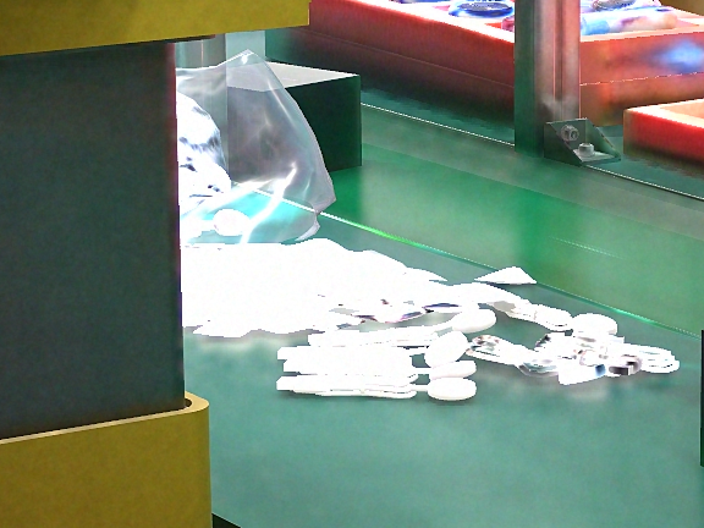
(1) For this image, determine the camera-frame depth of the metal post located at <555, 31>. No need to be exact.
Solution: 9 ft.
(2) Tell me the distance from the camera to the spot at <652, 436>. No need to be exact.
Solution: 6 ft.
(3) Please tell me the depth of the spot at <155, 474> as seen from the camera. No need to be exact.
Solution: 5 ft.
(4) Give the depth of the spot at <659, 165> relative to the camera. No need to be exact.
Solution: 8 ft.
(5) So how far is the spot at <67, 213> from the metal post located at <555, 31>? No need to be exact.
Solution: 4 ft.
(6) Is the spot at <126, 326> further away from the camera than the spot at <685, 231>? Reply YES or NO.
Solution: NO.
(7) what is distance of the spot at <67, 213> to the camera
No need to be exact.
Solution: 5 ft.
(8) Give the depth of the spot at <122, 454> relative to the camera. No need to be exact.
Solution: 5 ft.
